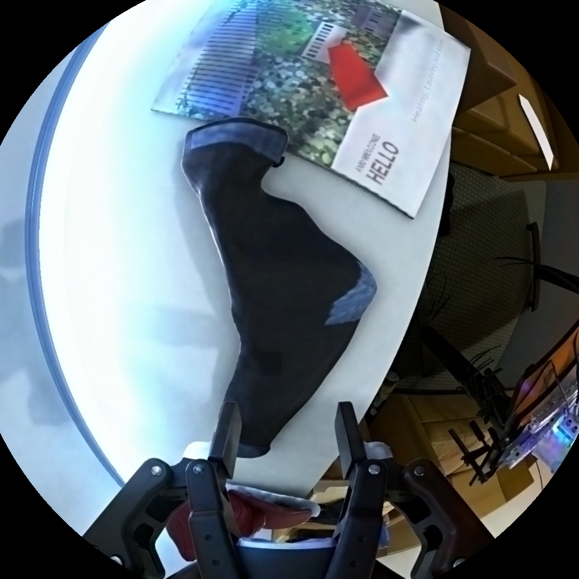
- the spot at (x=421, y=346) camera distance (cm): 94
- the black sock at (x=292, y=353) depth (from camera) (cm): 14
- camera depth of the spot at (x=126, y=390) (cm): 20
- far object the spot at (x=178, y=219) vs the spot at (x=100, y=330): spot at (x=100, y=330)
- Euclidean the black sock at (x=292, y=353)–the spot at (x=342, y=95) (cm): 18
- camera range to the spot at (x=342, y=95) (cm): 11
- the spot at (x=421, y=346) / the spot at (x=385, y=183) distance (cm): 107
- range to the spot at (x=396, y=264) (cm): 15
